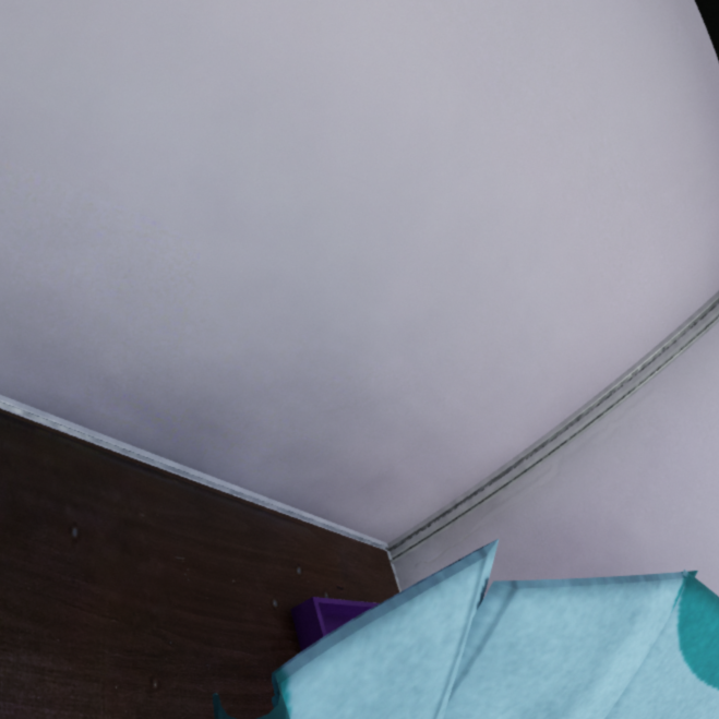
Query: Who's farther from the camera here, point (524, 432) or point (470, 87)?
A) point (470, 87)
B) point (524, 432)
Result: B)
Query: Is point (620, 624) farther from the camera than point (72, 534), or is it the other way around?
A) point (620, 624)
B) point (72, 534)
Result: B)
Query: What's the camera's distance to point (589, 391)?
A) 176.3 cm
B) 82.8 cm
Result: B)
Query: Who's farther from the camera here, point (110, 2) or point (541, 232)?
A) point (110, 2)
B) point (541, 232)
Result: B)
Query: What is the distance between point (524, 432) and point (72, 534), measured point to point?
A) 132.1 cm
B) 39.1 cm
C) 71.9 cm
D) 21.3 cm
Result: C)
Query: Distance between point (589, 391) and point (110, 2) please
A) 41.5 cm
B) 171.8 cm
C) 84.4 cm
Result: C)
